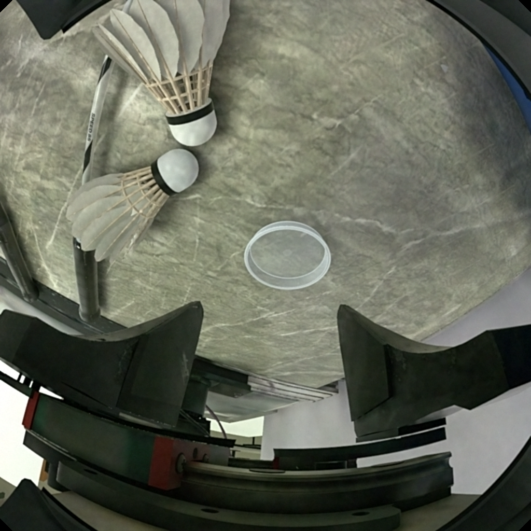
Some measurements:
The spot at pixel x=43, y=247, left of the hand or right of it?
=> Left
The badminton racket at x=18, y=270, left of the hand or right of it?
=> Left
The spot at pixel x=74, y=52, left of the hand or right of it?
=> Left
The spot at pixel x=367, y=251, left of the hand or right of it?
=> Right
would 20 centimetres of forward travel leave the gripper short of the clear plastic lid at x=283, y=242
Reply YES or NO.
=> NO
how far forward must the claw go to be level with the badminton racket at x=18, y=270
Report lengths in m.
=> Around 0.050 metres
